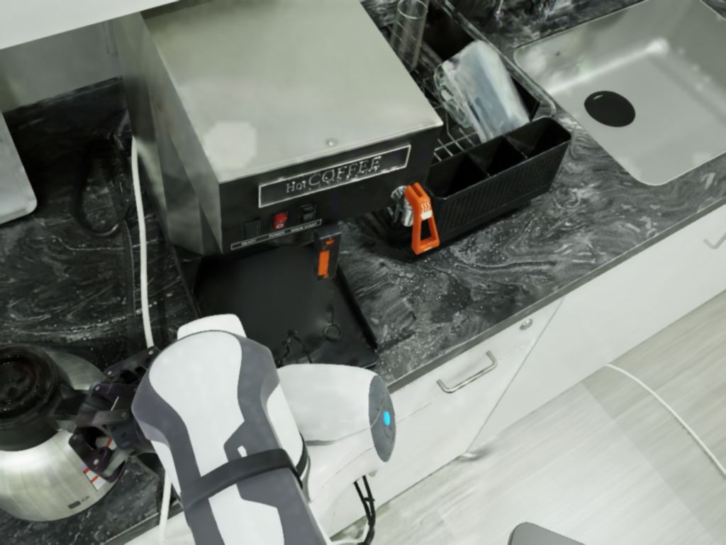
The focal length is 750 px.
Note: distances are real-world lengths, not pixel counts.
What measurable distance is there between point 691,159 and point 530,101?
57.4 cm

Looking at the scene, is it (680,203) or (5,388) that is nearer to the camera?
(5,388)

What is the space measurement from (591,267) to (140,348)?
68.9 cm

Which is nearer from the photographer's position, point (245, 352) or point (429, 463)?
point (245, 352)

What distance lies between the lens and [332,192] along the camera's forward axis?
27.63 inches

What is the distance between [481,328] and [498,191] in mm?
199

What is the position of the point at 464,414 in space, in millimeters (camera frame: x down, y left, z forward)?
(277, -198, 1474)

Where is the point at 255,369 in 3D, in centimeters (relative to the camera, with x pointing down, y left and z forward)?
(6.3, 7.0, 48.8)

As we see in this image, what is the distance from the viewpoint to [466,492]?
1807mm

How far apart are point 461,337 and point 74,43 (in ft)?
2.266

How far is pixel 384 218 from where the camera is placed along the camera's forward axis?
1.157 meters

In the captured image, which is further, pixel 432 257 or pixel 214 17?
pixel 432 257

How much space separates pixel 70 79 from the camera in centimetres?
110.6

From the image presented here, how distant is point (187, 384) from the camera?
1.553 feet

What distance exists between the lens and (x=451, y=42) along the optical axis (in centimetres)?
128.7

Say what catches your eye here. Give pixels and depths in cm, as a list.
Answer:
- white power cable (138, 193): 106.7 cm
- cutlery holder (463, 193): 103.4 cm

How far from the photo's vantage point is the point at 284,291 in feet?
3.522

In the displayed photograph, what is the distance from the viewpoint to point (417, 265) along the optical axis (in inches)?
45.01
